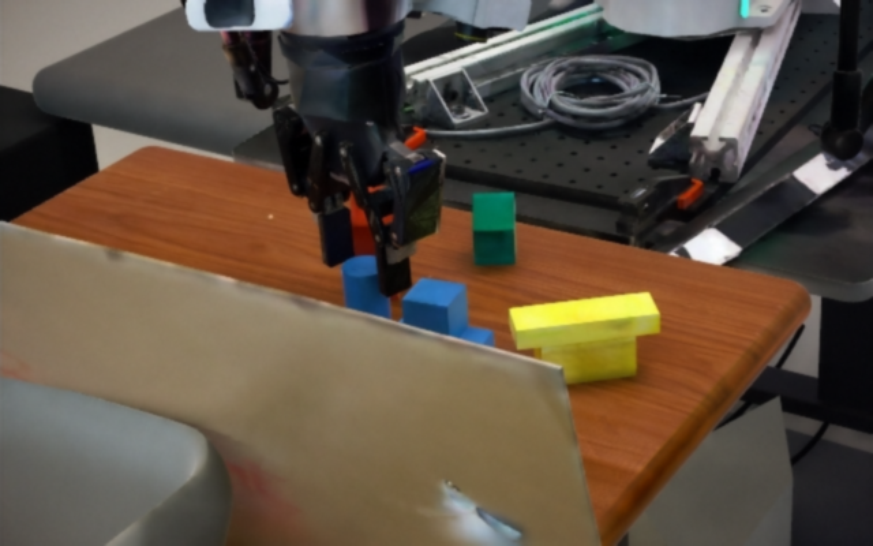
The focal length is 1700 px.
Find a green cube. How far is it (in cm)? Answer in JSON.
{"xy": [489, 250], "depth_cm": 120.6}
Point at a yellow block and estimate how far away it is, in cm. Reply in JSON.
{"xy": [568, 329], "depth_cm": 104.3}
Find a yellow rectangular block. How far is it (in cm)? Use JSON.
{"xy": [603, 363], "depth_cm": 105.9}
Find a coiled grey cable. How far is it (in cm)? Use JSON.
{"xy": [629, 103], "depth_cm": 148.4}
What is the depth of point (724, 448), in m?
2.03
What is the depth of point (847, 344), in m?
2.28
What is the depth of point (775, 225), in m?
1.32
